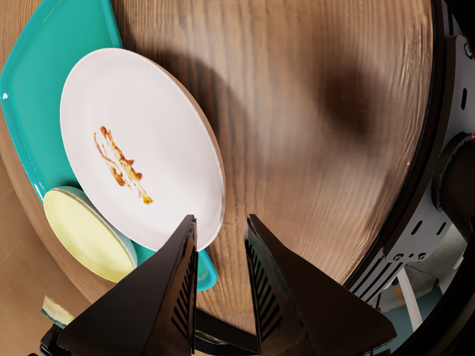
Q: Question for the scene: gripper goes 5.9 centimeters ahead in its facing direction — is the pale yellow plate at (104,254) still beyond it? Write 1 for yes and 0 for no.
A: 1
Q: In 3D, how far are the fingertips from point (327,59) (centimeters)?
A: 12.5
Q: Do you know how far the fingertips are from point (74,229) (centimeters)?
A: 30.0
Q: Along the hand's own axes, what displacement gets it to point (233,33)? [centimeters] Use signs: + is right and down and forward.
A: (+1.0, -9.6, +7.5)
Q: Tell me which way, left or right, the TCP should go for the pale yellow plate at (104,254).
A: left
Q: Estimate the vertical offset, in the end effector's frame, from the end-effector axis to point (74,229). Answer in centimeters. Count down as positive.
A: +14.3
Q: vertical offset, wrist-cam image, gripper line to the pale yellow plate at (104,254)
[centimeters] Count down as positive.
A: +18.0
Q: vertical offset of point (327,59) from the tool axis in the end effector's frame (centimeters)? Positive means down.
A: -8.4
